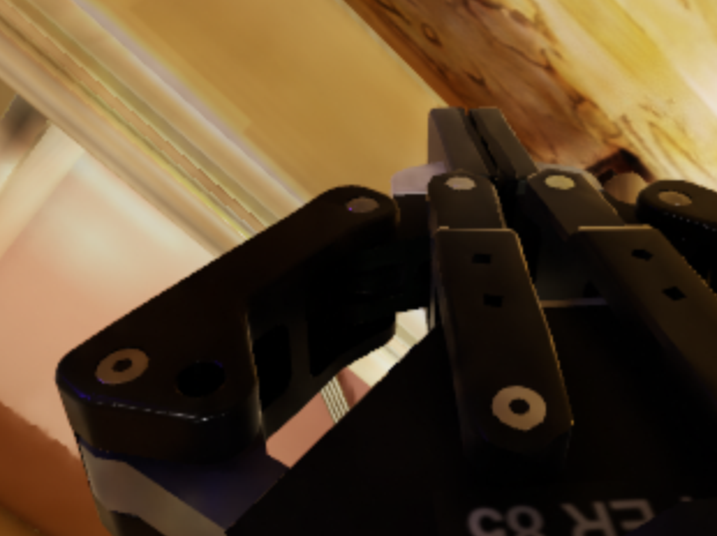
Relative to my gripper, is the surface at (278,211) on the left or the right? Left
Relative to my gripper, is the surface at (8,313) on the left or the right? Left
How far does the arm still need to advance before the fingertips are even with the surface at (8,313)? Approx. 200 millimetres
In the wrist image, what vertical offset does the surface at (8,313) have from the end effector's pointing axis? Down by 188 millimetres
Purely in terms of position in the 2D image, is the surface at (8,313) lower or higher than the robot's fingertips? Lower
